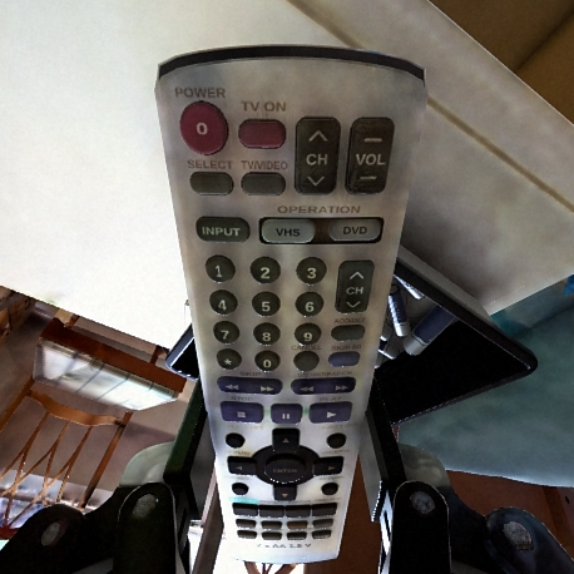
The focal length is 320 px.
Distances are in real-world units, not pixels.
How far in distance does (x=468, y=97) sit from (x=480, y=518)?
150 millimetres

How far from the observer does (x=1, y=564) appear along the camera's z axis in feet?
0.217

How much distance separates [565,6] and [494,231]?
0.195 m

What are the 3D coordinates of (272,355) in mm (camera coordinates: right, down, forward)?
(-4, 18, 84)

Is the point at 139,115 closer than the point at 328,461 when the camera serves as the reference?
No

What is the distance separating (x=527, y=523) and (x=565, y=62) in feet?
0.932

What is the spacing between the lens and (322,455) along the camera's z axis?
108 millimetres

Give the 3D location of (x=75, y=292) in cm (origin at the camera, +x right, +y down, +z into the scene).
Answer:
(-19.7, 0.5, 30.5)

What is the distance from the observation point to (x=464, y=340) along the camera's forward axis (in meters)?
0.215

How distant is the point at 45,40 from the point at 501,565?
0.782 feet

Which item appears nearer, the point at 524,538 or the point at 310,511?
the point at 524,538

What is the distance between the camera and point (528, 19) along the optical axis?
23.2 centimetres

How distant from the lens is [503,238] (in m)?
0.179

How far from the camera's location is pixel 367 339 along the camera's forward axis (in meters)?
0.084

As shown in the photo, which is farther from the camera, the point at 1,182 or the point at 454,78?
the point at 1,182

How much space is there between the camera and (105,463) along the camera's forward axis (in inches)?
52.56

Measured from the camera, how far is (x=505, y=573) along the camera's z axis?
68mm

